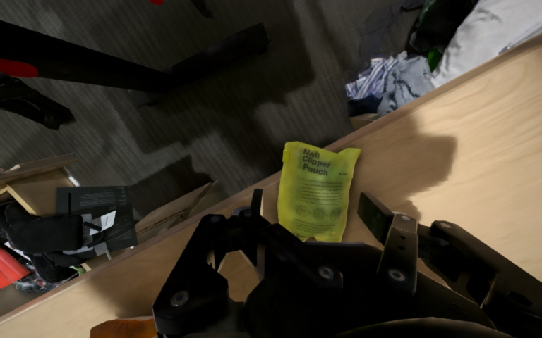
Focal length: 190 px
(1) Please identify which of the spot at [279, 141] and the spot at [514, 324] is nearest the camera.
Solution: The spot at [514, 324].
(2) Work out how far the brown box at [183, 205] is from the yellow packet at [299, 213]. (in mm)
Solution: 691 millimetres.
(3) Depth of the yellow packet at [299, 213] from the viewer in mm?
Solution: 163 millimetres.
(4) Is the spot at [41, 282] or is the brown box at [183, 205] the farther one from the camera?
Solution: The brown box at [183, 205].
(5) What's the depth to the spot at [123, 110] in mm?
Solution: 908 millimetres.
